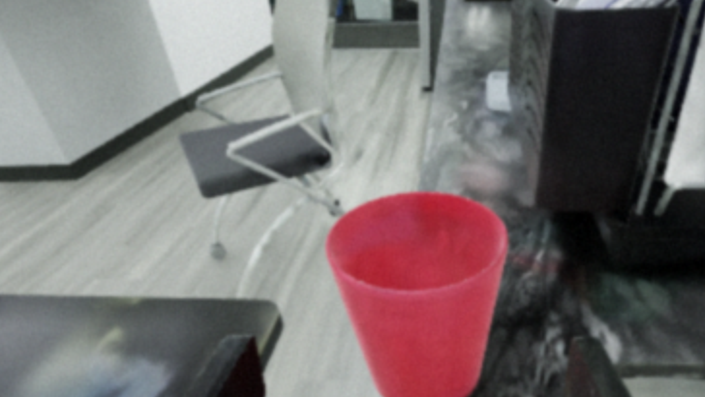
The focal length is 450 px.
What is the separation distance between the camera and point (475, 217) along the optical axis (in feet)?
0.682

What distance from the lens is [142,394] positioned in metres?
0.301

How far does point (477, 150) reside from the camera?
1.527 ft

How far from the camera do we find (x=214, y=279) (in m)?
1.804

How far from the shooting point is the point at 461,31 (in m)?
1.025

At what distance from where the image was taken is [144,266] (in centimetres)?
194.4

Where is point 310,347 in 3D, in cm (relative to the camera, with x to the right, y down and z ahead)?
(-11.3, 47.3, 142.0)

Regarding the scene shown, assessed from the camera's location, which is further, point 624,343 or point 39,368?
point 39,368

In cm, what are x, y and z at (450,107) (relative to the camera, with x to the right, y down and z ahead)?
(13.4, -11.5, 59.0)

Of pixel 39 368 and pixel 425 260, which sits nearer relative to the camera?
pixel 425 260

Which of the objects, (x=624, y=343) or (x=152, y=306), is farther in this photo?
(x=152, y=306)

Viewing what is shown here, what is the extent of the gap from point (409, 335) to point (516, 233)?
0.189 m

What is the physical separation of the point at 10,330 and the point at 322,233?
5.353ft

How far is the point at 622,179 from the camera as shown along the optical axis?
0.247 m

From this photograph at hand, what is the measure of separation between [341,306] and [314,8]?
3.067ft

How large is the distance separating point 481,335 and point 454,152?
0.307 m

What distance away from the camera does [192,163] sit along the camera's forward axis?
4.795ft
